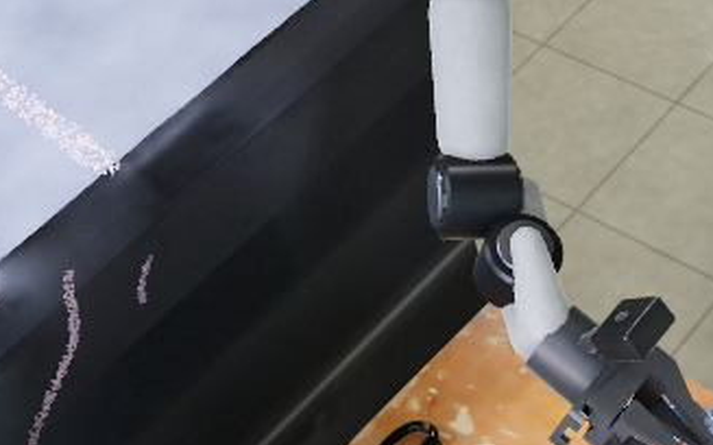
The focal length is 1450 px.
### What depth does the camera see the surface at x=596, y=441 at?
1020 millimetres

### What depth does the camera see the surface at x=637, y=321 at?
922 millimetres

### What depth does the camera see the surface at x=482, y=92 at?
1047 millimetres

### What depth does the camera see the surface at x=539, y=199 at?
1067 millimetres

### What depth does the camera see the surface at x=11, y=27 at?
1436 millimetres

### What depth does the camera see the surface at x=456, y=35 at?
1047 millimetres

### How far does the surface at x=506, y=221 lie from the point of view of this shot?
1040 millimetres

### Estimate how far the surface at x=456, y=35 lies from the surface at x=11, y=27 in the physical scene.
564 millimetres

